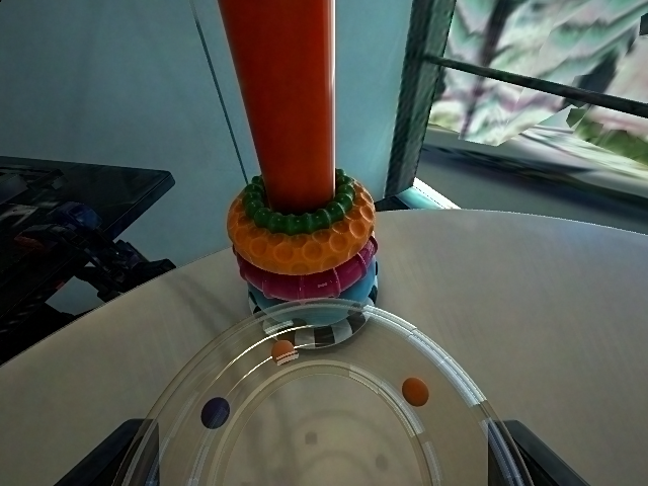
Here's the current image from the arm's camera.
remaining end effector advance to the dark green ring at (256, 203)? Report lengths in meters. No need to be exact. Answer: 0.06 m
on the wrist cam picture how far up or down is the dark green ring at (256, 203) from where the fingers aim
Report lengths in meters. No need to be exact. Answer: 0.07 m up
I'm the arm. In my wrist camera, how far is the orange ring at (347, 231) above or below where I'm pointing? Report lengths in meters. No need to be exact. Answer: 0.06 m up
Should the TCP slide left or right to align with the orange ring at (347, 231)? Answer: right
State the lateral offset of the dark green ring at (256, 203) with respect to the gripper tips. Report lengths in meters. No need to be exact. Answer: 0.04 m to the left
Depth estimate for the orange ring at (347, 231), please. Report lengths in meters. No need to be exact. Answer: 0.13 m
